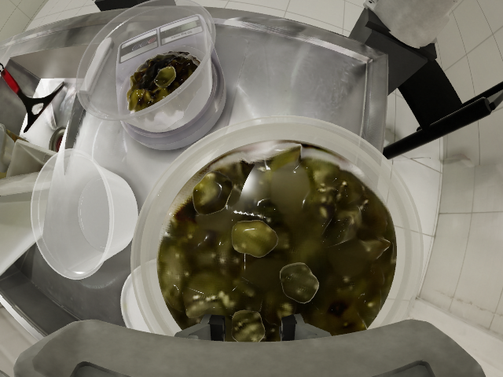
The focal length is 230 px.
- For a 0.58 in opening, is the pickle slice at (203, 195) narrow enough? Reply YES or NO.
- NO
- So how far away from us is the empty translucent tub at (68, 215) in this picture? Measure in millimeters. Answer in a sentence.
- The range from the camera to the empty translucent tub at (68, 215) is 274 mm.
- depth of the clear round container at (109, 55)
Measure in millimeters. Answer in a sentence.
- Seen from the camera, the clear round container at (109, 55) lies at a depth of 205 mm.
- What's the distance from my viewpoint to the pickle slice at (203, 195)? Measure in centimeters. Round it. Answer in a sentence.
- The depth of the pickle slice at (203, 195) is 14 cm.
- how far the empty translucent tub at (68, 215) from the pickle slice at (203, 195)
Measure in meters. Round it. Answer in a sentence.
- The empty translucent tub at (68, 215) and the pickle slice at (203, 195) sit about 0.29 m from each other.
